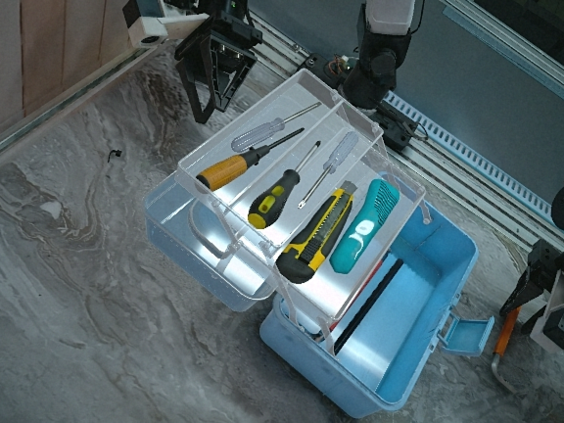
What is the depth value of the dark hex key seen at x=384, y=283? I need it in cm. Just the number. -> 66.6
What is the depth value of the teal utility knife seen at x=375, y=201? I need it in cm. Just the number. -> 62.6
What is the depth value of the clear handled screwdriver seen at x=339, y=155? I need it in cm. Just the number. -> 60.2
What is the depth value of the surface at x=204, y=296? I need it in cm. Just the number. -> 58.4
What is the depth value of the orange handled screwdriver seen at x=218, y=174? I need it in cm. Just the number. -> 51.5
What is the depth value of the surface at x=20, y=101? I need it in cm. Just the number. -> 67.1
